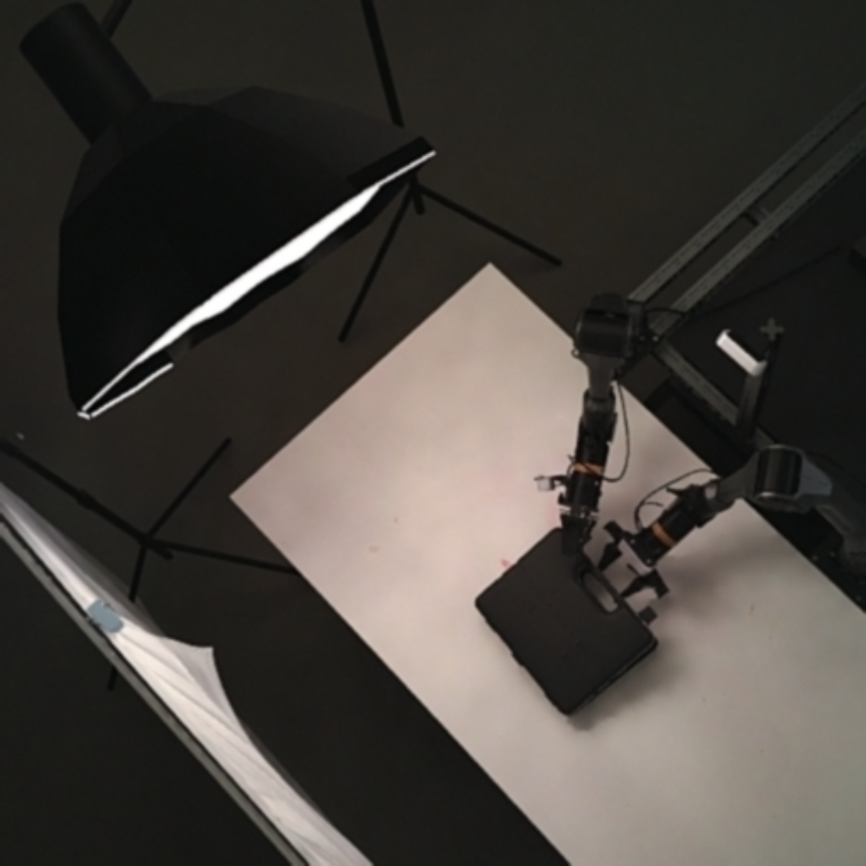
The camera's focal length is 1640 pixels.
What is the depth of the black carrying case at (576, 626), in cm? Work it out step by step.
Real size ≈ 27.8 cm
Opposite edges: (519, 558), (620, 678)
Size in pixels = √((620 - 519)² + (678 - 558)²) = 157 px
Depth = focal length · real size / size in pixels = 1640 · 27.8 / 157 = 290.4 cm
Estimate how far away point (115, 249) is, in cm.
205.4
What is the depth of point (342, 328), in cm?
401.7
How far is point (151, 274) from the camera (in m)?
1.993
